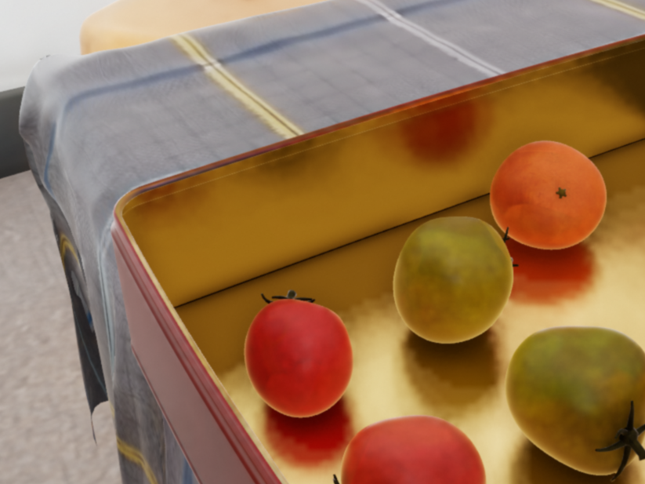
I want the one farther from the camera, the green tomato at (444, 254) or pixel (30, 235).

Pixel (30, 235).

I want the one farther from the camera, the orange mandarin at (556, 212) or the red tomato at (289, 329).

The orange mandarin.

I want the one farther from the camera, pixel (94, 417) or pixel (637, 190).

Pixel (94, 417).

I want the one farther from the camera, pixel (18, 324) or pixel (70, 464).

Pixel (18, 324).

